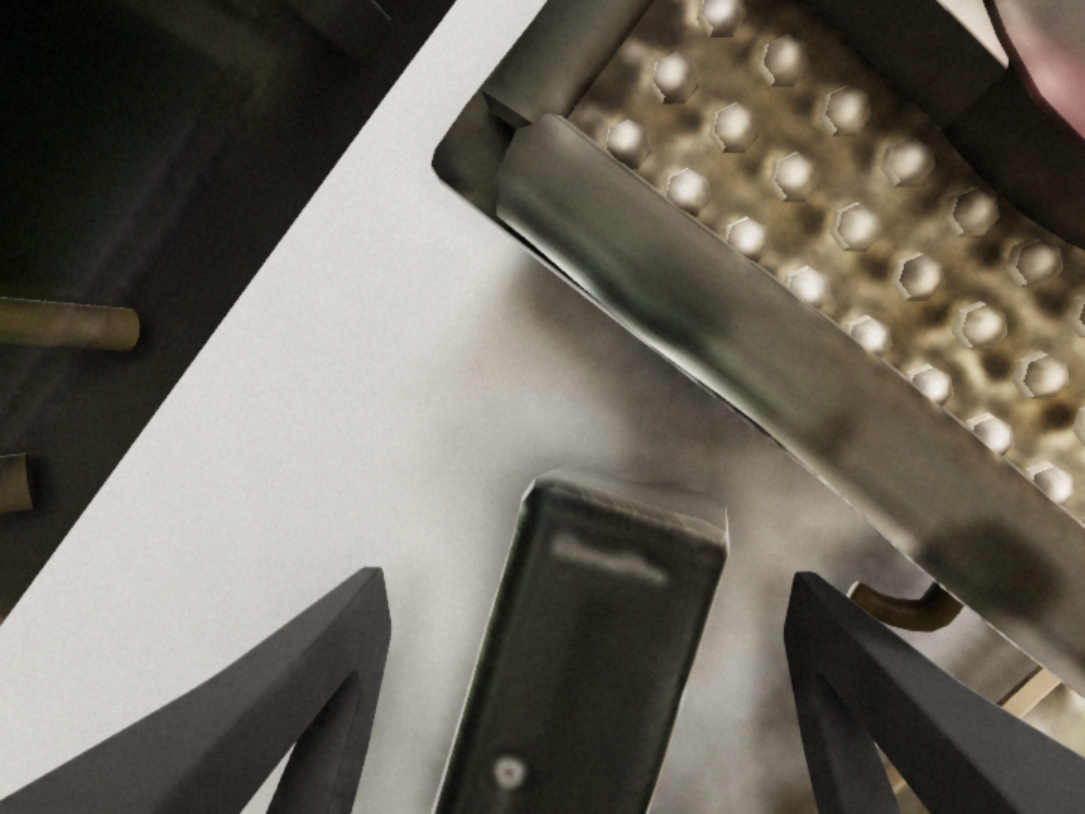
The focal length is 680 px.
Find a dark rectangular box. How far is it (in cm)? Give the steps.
Position in the image: (607, 640)
Edges: (484, 628), (687, 687)
Size in pixels = √((687 - 484)² + (687 - 628)²) = 211 px
Actual size ≈ 3.5 cm
Distance from the camera = focal length · actual size / size in pixels = 680 · 3.5 / 211 = 11.3 cm
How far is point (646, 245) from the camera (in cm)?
6.6
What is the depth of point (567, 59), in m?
0.065
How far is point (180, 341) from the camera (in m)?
0.522
